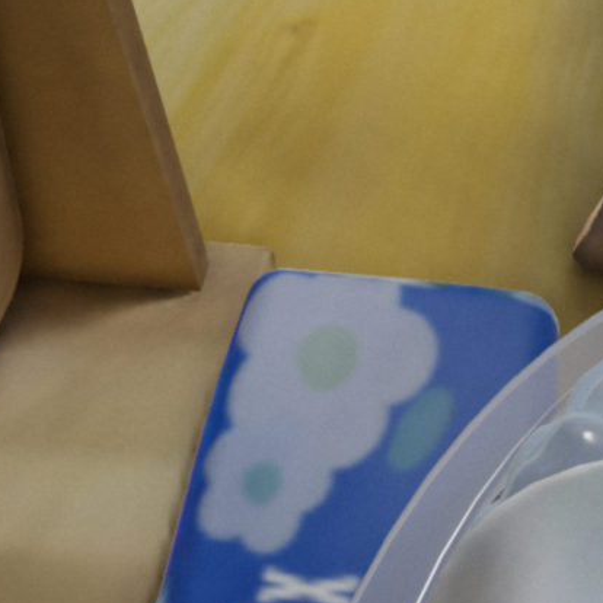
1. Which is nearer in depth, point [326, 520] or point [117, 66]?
I'd say point [326, 520].
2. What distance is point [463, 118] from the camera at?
Roughly 26 centimeters from the viewpoint.
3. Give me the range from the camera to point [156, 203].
About 18 centimeters.
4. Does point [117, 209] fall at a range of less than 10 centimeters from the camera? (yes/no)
No
